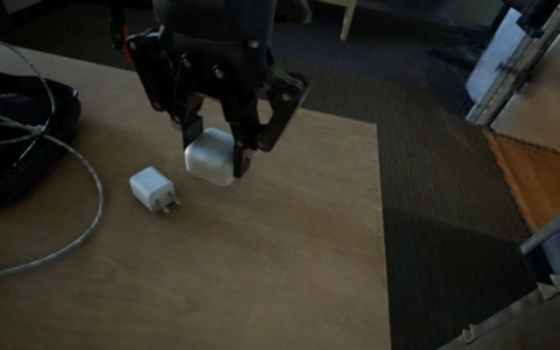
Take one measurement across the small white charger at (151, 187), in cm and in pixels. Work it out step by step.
Physical size ≈ 3.7 cm
Endpoints: (137, 173), (167, 203)
Size in the image = √((167 - 137)² + (203 - 173)²) = 42 px
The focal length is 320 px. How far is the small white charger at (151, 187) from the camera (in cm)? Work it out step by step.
Distance from the camera = focal length × physical size / size in the image = 320 × 3.7 / 42 = 28.2 cm
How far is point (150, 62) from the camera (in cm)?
23.8
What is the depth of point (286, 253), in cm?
27.2
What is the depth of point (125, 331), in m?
0.214
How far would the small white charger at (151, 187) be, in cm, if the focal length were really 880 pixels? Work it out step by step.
Distance from the camera = focal length × physical size / size in the image = 880 × 3.7 / 42 = 77.5 cm
